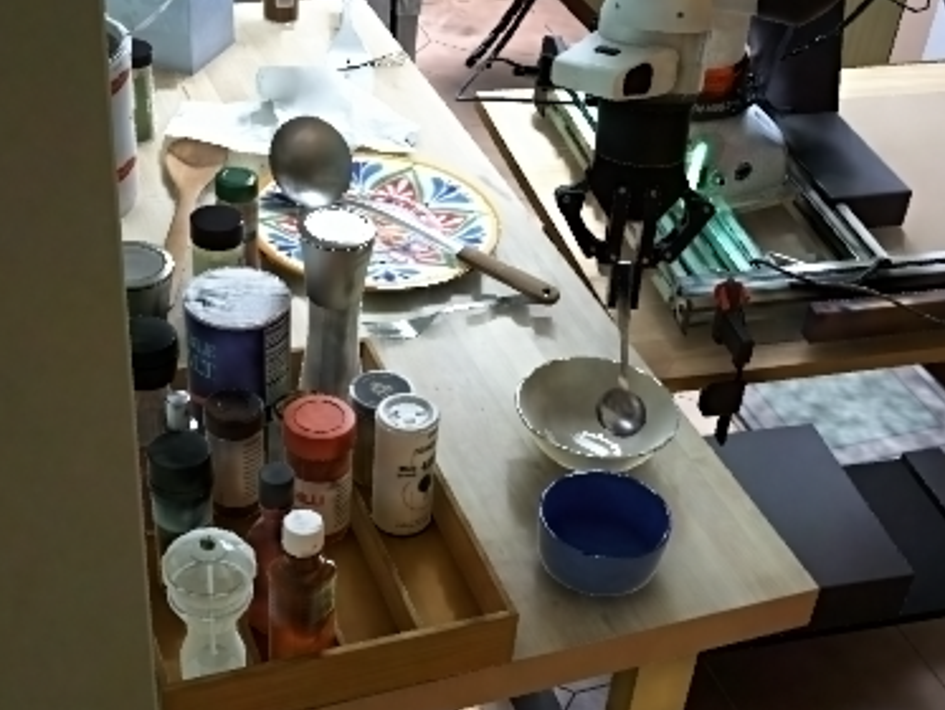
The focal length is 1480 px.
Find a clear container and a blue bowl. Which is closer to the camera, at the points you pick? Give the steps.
Clear container: pixel (209, 574), depth ≈ 97.4 cm
Blue bowl: pixel (591, 508), depth ≈ 124.5 cm
Compare the depths: 97.4 < 124.5
Closer: clear container
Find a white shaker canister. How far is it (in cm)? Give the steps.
Pixel: (391, 488)
Opposite edges: (401, 536), (409, 393)
Size in pixels = √((409 − 401)² + (536 − 393)²) = 143 px
True size ≈ 11.9 cm
Depth = focal length × true size / size in pixels = 1480 × 11.9 / 143 = 123.2 cm
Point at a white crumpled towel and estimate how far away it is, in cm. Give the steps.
Pixel: (221, 125)
Opposite edges: (179, 110), (392, 110)
Size in pixels = 392 − 179 = 213 px
True size ≈ 24.5 cm
Depth = focal length × true size / size in pixels = 1480 × 24.5 / 213 = 170.2 cm
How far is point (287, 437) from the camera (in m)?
1.119
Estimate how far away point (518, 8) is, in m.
1.411
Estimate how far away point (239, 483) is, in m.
1.168
